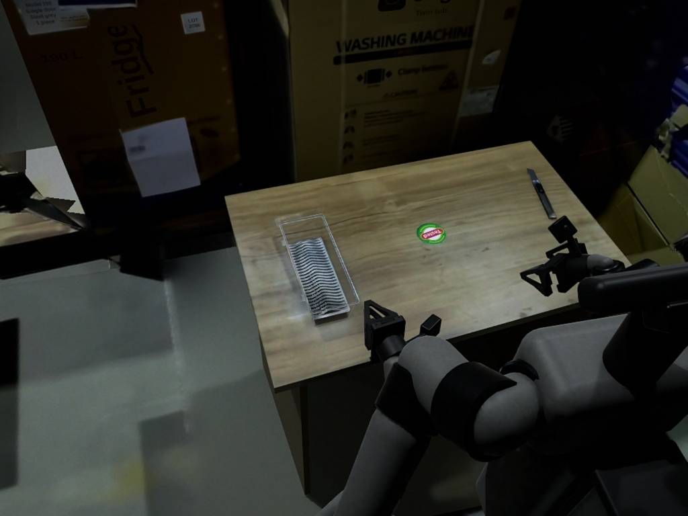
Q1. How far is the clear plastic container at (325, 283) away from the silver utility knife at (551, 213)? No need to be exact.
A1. ~0.7 m

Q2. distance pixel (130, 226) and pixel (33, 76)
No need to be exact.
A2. ~0.7 m

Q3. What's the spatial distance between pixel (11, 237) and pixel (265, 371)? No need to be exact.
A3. ~1.1 m

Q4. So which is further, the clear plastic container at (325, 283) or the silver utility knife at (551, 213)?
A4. the silver utility knife

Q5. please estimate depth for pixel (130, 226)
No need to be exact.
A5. ~2.2 m

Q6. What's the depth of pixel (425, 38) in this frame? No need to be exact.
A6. ~2.0 m

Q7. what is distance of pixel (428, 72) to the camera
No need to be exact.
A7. ~2.1 m

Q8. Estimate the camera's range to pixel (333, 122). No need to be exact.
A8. ~2.2 m

